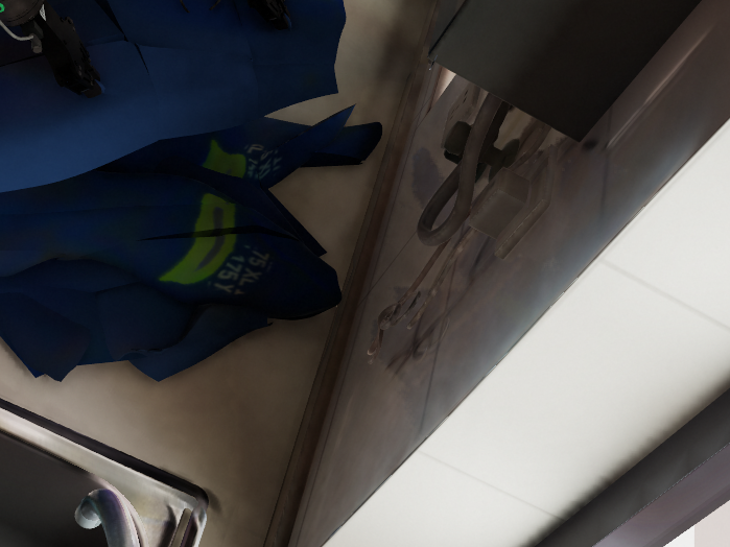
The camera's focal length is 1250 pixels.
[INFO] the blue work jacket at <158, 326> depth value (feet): 5
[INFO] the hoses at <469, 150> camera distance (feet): 4
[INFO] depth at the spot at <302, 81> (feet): 6
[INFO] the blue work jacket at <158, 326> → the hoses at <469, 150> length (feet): 2
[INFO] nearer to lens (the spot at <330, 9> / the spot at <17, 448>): spot at <17, 448>
